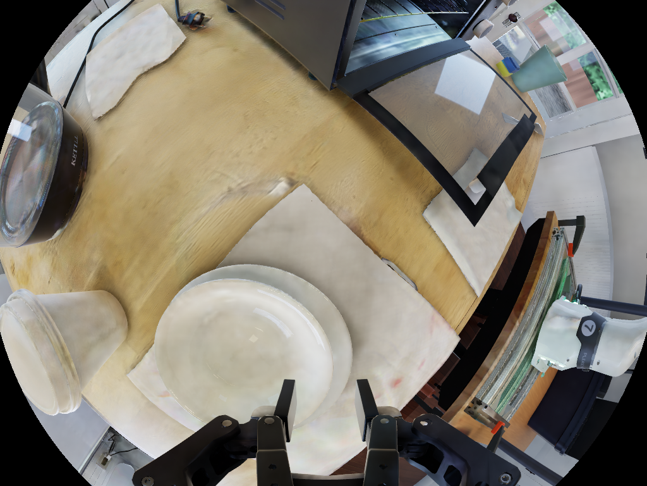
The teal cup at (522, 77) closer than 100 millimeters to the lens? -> No.
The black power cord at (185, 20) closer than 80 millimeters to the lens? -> No.
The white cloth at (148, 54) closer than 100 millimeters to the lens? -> No.
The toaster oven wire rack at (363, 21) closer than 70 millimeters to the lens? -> No.
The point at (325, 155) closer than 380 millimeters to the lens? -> Yes.
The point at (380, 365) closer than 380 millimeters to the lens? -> Yes.
